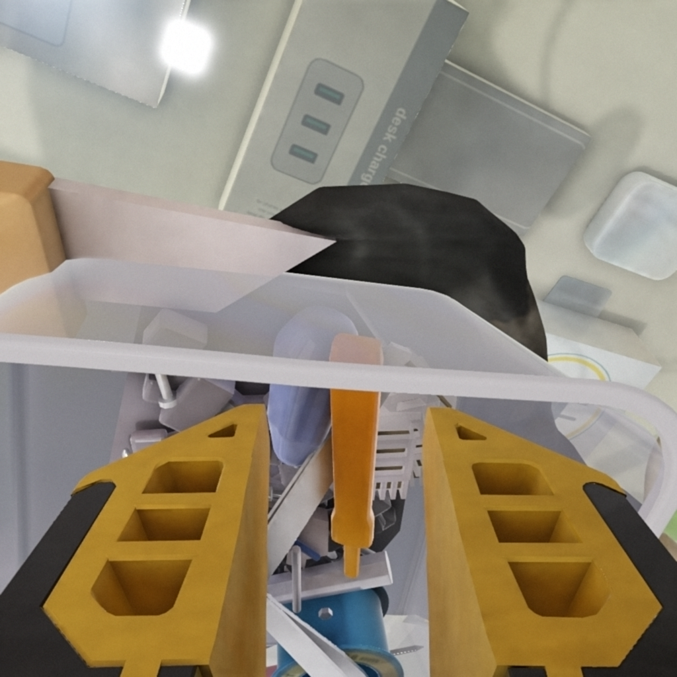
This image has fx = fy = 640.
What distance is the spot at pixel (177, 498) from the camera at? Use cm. Approximately 9.2 cm.
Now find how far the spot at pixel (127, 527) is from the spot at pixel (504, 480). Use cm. 5.8 cm
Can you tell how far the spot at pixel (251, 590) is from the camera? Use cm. I'd estimate 9.6 cm.
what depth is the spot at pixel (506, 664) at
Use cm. It's roughly 6.4 cm from the lens.
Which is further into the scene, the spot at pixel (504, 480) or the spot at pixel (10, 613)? I'd go with the spot at pixel (504, 480).
